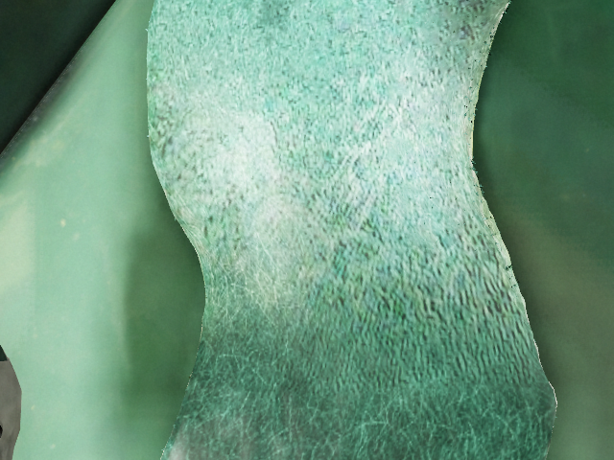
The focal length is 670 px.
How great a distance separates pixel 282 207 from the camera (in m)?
0.122

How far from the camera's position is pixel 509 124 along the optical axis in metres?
0.139

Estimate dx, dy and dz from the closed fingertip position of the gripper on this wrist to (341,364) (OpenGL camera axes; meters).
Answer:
(0.004, -0.004, -0.014)

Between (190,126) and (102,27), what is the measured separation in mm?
36

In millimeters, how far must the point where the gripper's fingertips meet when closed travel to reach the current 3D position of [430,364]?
24

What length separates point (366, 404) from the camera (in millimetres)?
116

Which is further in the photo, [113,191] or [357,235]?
[113,191]

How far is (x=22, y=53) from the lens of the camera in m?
0.128

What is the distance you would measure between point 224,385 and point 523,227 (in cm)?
6.8

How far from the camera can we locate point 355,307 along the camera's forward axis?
4.66 inches

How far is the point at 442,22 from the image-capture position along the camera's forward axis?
0.400ft

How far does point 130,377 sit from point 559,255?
3.59 inches

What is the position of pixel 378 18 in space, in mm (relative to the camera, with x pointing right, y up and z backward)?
(13, 39, -122)

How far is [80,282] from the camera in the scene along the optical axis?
0.456 feet

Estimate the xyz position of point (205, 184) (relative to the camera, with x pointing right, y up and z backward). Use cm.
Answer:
(-1.9, 0.9, -12.6)

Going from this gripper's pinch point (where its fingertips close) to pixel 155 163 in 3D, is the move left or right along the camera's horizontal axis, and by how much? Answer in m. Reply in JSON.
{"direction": "left", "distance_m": 0.032}

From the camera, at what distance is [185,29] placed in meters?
0.126

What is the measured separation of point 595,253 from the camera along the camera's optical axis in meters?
0.136

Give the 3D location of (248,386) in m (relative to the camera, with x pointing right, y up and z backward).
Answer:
(-0.010, -0.028, -0.118)

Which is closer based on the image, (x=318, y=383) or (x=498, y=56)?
(x=318, y=383)

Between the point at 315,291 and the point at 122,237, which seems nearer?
the point at 315,291

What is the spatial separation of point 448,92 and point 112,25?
73mm

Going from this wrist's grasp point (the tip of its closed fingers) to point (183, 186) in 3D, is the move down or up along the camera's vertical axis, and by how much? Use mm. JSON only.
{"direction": "up", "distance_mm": 28}

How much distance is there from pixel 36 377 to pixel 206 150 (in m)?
0.060
